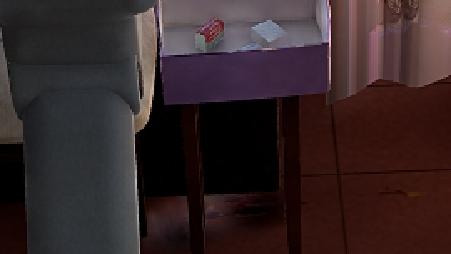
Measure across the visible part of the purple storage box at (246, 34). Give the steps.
Real span ≈ 33.2 cm
Edge pixels: (159, 42), (330, 27)
Span in the image = √((330 − 159)² + (42 − 27)²) = 172 px
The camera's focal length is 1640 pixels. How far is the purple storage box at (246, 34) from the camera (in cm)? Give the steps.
Depth = focal length × real span ÷ span in the image = 1640 × 33.2 ÷ 172 = 316.6 cm
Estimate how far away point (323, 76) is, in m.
3.003
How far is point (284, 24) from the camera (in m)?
3.186
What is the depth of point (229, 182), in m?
3.534
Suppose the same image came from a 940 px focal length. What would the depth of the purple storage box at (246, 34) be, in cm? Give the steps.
Depth = focal length × real span ÷ span in the image = 940 × 33.2 ÷ 172 = 181.4 cm
